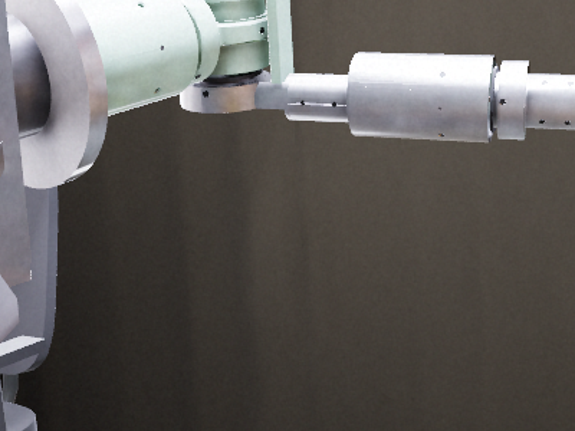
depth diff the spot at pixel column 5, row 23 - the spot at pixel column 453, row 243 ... -1.49 m
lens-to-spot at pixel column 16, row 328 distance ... 1.91 m
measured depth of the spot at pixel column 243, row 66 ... 0.70 m
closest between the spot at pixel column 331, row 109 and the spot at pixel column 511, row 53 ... the spot at pixel column 331, row 109
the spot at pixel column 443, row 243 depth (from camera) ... 1.97 m
